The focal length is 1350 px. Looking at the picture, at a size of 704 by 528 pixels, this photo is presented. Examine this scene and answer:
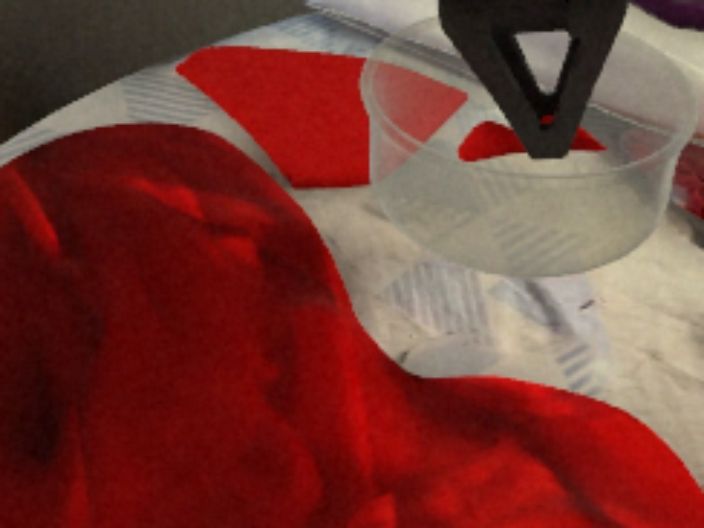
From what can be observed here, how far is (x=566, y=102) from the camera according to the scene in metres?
0.516

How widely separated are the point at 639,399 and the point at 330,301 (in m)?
0.120

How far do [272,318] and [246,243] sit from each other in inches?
1.66

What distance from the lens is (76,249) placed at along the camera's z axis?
0.532 metres

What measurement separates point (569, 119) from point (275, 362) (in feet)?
0.489

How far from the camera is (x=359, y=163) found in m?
0.599

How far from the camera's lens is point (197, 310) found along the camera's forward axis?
0.500m

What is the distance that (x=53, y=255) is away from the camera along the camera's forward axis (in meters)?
0.531

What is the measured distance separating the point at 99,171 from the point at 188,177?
0.127ft

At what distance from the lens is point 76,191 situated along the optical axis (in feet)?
1.862

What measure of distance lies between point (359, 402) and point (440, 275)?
0.094 metres

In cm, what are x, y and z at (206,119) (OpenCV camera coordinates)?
(-6.7, -6.6, 63.4)

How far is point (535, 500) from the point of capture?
41.1 centimetres

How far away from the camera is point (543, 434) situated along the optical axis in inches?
17.91

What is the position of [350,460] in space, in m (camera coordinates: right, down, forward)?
(0.000, 0.065, 0.445)

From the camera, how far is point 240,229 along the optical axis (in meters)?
0.528

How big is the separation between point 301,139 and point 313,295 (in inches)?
5.17

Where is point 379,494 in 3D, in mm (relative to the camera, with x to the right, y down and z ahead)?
(9, 75, 434)
